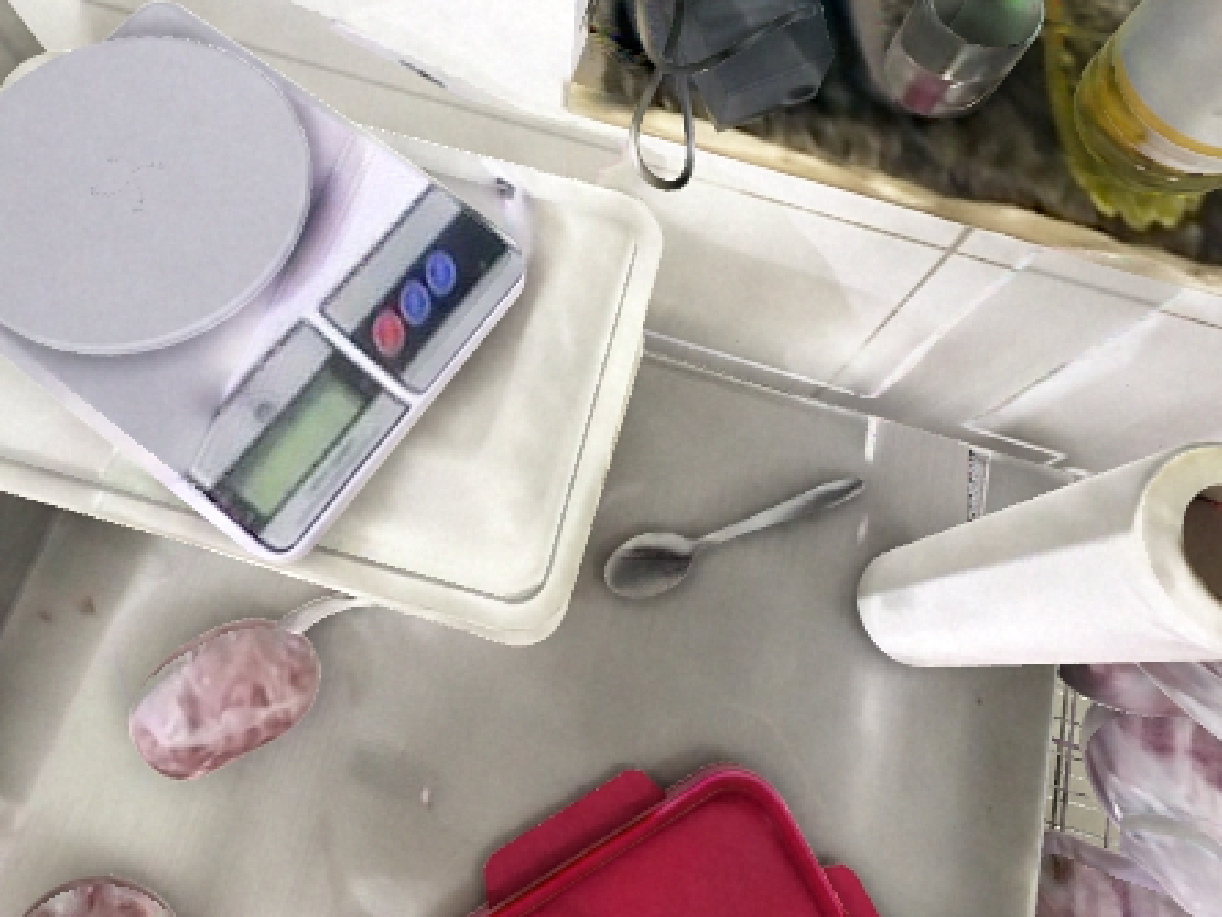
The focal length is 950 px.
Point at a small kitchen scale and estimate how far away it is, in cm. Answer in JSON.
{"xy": [311, 306], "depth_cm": 36.1}
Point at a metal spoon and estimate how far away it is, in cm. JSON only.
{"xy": [627, 572], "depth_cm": 59.4}
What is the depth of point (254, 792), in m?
0.546
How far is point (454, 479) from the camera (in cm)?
37.5
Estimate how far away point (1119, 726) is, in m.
0.640
